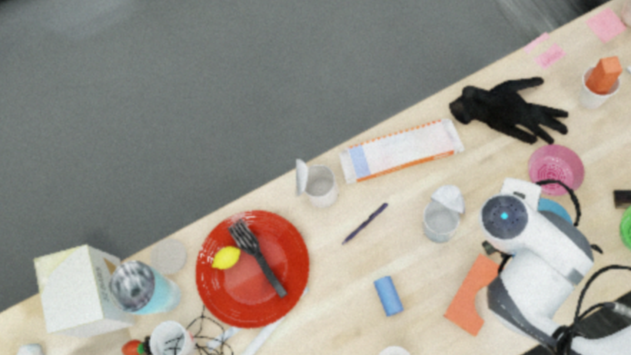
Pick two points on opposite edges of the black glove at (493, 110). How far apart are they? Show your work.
Physical size ≈ 26.6 cm
Opposite edges: (450, 110), (566, 110)
Size in the image = 566 − 450 = 116 px
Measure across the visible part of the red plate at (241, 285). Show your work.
Physical size ≈ 26.1 cm
Opposite edges: (251, 210), (251, 329)
Size in the image = 329 − 210 = 119 px
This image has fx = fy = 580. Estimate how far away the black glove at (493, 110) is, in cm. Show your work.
Distance from the camera = focal length × physical size ÷ size in the image = 580 × 26.6 ÷ 116 = 133.0 cm
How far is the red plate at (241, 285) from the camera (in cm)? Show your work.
Distance from the camera = focal length × physical size ÷ size in the image = 580 × 26.1 ÷ 119 = 127.2 cm
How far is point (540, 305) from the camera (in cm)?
85.4
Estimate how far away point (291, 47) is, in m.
2.74
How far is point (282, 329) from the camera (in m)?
1.26
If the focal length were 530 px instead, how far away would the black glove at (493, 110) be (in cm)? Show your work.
Distance from the camera = focal length × physical size ÷ size in the image = 530 × 26.6 ÷ 116 = 121.5 cm
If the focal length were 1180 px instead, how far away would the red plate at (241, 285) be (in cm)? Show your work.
Distance from the camera = focal length × physical size ÷ size in the image = 1180 × 26.1 ÷ 119 = 258.8 cm
